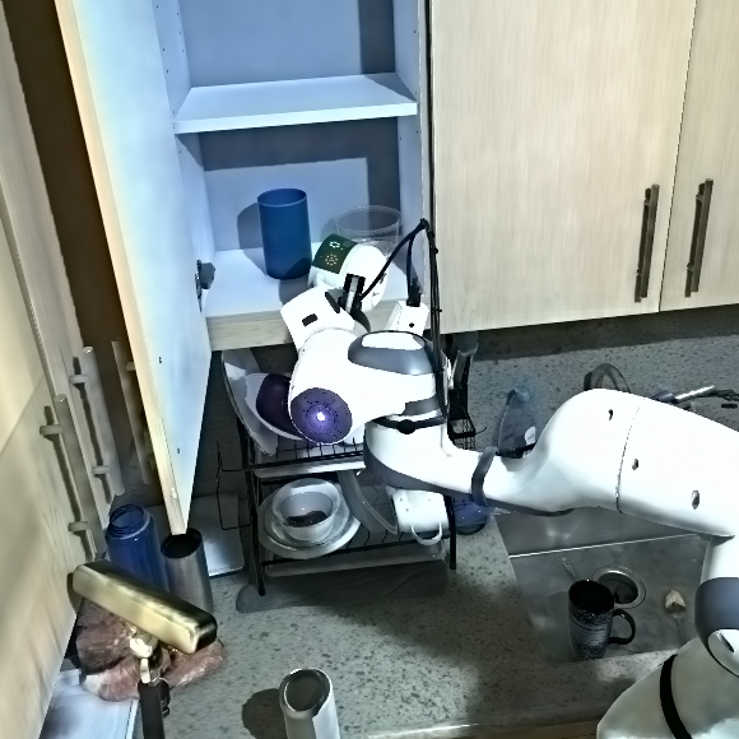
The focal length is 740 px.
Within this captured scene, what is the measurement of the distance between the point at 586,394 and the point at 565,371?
1034 mm

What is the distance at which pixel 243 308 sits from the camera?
1.279 m

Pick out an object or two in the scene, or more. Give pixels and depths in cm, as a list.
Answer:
- cupboard door [575, 219]: 121.1 cm

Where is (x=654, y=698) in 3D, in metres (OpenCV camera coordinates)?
(0.312, 0.348, 0.896)

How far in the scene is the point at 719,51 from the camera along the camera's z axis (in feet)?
3.554

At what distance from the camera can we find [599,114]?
3.651 ft

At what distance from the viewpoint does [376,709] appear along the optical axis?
4.620 ft

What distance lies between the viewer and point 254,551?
5.103ft

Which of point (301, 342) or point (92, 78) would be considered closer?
point (92, 78)

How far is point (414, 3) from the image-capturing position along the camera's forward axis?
3.414 feet

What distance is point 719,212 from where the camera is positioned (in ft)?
4.059

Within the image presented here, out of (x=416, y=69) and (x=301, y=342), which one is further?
(x=416, y=69)

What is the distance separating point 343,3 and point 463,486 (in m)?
0.900

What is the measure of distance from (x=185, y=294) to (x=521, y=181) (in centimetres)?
55.8

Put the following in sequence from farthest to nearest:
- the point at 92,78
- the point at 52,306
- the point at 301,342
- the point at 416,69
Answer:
the point at 416,69, the point at 301,342, the point at 52,306, the point at 92,78

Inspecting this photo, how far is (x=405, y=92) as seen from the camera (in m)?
1.175

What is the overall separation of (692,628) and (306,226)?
3.872ft

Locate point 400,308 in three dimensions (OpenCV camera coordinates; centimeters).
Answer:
(3.8, -8.4, 92.6)
